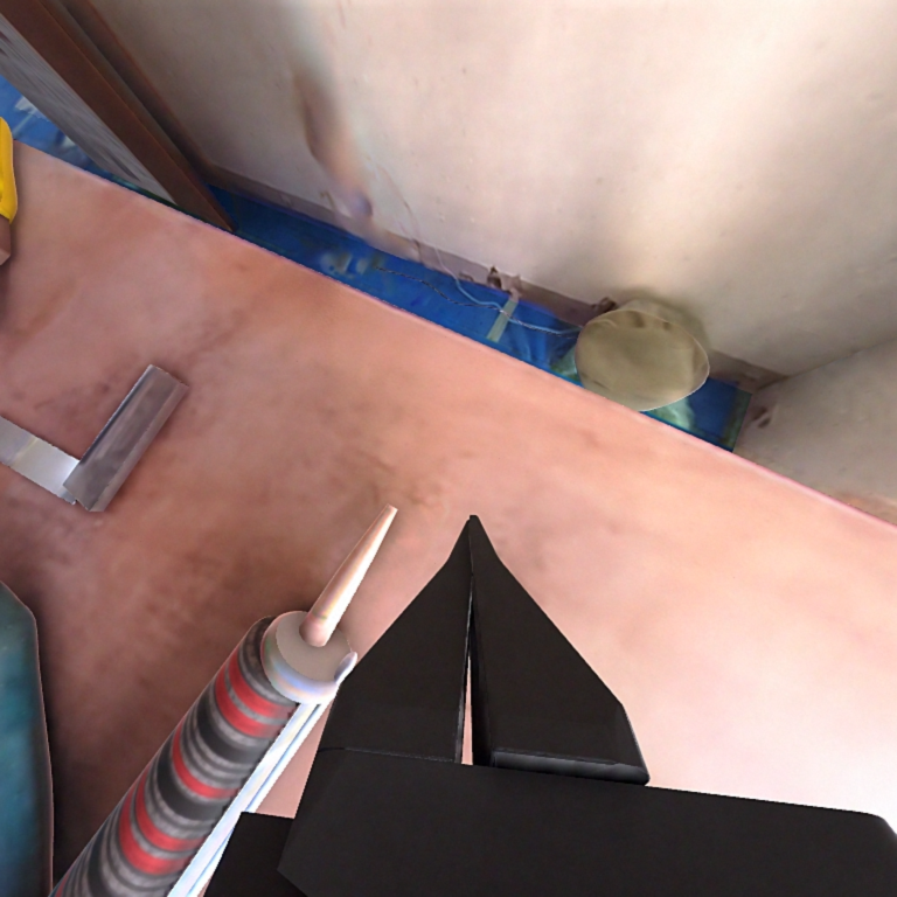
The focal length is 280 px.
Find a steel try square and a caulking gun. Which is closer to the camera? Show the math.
Steel try square: pixel (55, 472), depth ≈ 19.6 cm
Caulking gun: pixel (300, 672), depth ≈ 12.0 cm
Depths: 12.0 < 19.6
Closer to the camera: caulking gun
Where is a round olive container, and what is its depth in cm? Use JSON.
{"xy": [649, 359], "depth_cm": 70.8}
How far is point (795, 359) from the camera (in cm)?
73.6
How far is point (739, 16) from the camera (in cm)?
37.3
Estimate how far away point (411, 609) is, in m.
0.060
